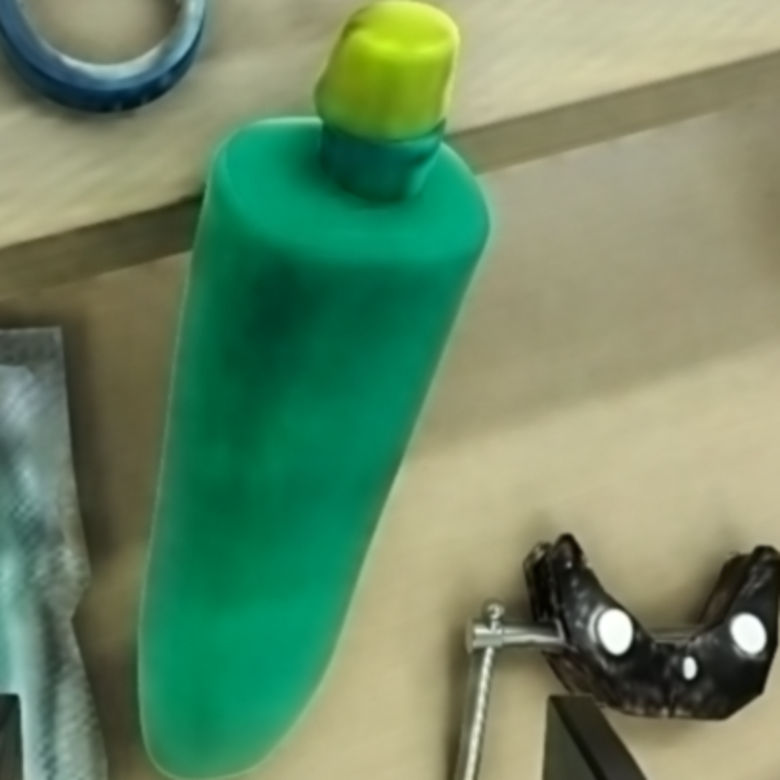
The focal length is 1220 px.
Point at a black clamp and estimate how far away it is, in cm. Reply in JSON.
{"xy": [723, 675], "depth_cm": 34.0}
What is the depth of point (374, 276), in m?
0.187
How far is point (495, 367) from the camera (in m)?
0.373
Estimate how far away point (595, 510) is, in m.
0.369
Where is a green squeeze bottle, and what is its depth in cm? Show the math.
Position in the image: (273, 458)
Edge pixels: (166, 415), (398, 469)
Size in pixels = sqrt((398 - 166)**2 + (469 - 415)**2) = 238 px
Real size ~ 4.5 cm
Depth = focal length * real size / size in pixels = 1220 * 4.5 / 238 = 23.1 cm
